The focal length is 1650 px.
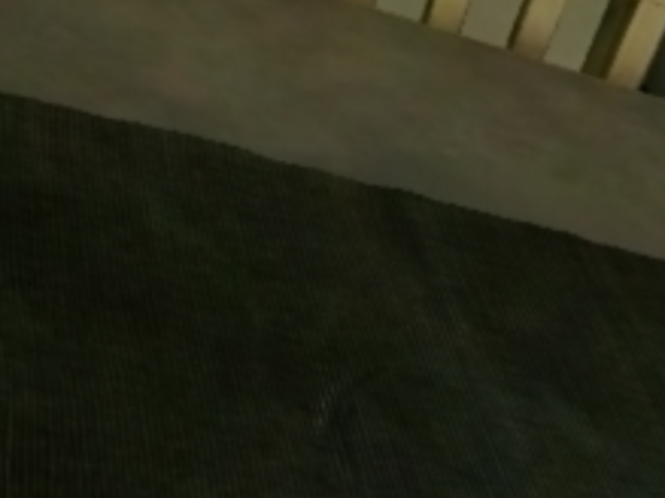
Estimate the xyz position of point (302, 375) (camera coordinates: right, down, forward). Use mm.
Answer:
(-12, 47, 623)

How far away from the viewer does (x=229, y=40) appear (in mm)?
855

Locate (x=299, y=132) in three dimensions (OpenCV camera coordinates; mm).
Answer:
(-16, -57, 800)

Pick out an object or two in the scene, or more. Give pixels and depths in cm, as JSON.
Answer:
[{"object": "dark gray placemat", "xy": [244, 323], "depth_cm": 63.6}]

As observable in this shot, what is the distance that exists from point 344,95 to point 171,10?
0.332 feet

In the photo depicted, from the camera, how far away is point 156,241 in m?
0.66

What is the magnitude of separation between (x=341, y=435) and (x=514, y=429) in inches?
3.30

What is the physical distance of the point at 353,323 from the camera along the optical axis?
666mm

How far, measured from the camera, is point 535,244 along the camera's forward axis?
0.79m

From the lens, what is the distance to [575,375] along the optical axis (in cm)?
70.5

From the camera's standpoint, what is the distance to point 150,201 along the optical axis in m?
0.68

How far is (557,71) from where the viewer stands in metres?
1.01

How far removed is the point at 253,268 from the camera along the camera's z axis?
67.0 centimetres
